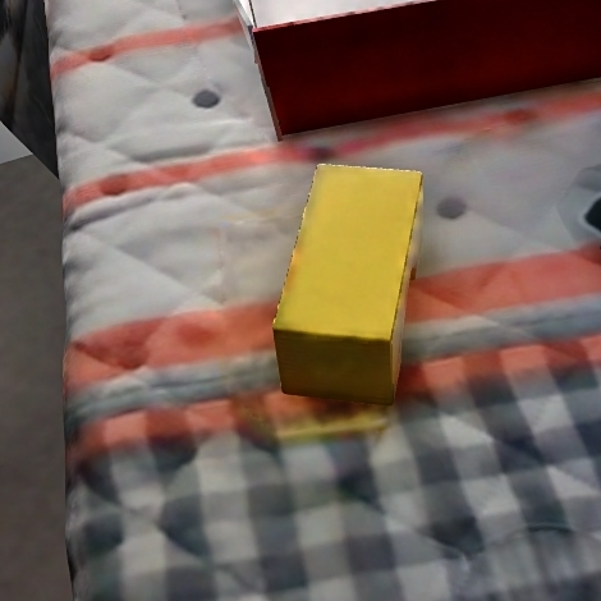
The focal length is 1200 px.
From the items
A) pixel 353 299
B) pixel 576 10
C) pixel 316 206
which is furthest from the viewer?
pixel 576 10

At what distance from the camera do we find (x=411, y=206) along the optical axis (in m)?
0.312

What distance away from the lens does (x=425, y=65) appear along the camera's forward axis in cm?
36.5

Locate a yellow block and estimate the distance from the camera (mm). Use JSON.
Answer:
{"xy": [379, 235], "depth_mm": 306}

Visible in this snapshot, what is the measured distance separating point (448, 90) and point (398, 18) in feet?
0.110

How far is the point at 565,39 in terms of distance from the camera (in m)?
0.366

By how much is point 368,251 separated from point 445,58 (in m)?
0.090

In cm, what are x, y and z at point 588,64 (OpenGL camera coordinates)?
(9.0, 7.4, -37.5)

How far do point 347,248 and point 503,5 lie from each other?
0.100 meters

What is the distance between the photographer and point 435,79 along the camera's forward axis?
36.9 cm

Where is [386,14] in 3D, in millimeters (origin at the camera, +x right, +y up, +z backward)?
(25, 83, -349)

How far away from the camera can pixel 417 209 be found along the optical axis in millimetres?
315

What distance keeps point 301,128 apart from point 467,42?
57 millimetres

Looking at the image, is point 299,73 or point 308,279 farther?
point 299,73

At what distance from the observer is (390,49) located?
0.358m

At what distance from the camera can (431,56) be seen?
362mm

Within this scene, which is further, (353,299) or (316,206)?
(316,206)

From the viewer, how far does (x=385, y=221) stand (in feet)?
1.015
